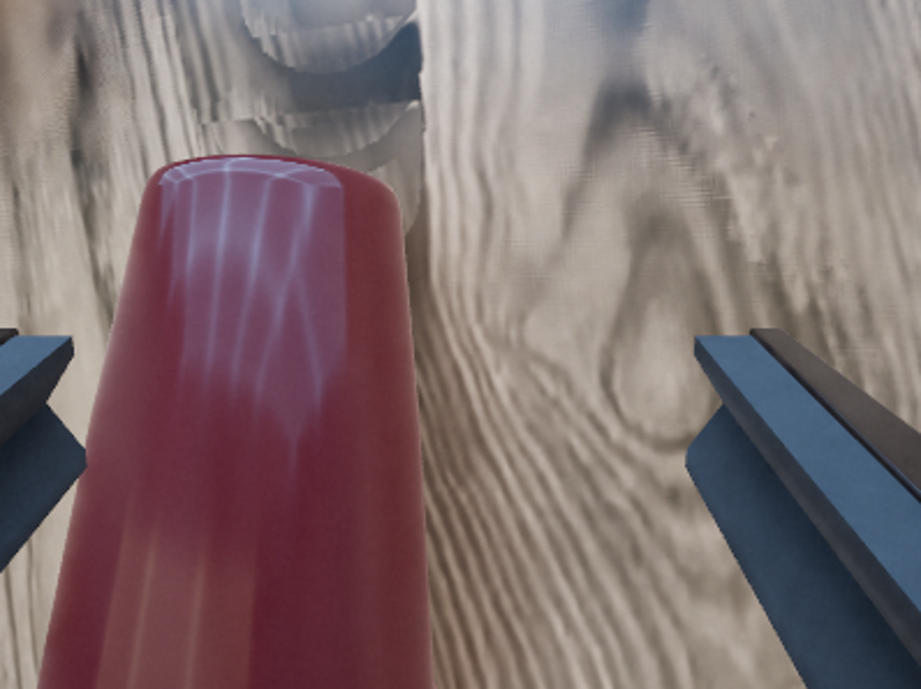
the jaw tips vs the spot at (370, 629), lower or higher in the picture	Higher.
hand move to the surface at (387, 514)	Left: 0 centimeters / down: 5 centimeters / forward: 3 centimeters.
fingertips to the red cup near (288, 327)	4 centimeters.
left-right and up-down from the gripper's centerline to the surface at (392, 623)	Left: 0 centimeters / down: 6 centimeters.
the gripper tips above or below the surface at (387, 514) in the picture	Above.
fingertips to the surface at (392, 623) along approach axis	2 centimeters.
